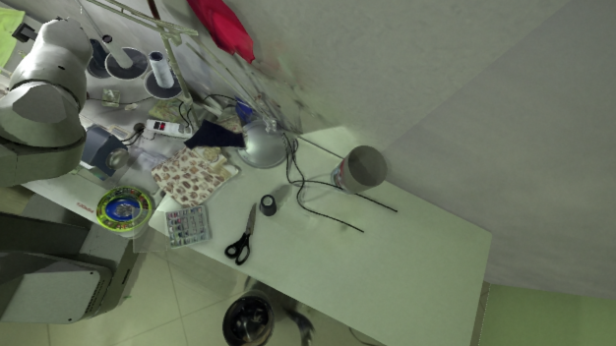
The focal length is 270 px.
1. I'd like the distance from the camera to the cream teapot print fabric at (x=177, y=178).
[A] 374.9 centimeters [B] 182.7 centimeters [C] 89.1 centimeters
C
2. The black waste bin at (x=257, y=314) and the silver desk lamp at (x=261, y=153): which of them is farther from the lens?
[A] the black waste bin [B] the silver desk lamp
A
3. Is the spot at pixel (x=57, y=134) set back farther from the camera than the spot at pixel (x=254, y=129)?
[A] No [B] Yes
A
